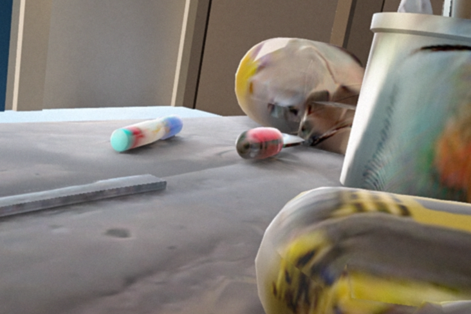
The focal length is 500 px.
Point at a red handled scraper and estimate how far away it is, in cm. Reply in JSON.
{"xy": [251, 143], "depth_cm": 40.9}
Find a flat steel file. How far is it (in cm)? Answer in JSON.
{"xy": [8, 202], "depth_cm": 23.7}
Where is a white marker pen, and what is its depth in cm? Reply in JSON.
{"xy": [125, 139], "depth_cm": 38.4}
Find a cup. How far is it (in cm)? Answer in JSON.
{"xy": [439, 139], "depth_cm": 32.9}
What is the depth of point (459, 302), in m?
0.117
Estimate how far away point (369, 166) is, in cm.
35.5
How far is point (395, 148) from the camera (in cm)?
34.1
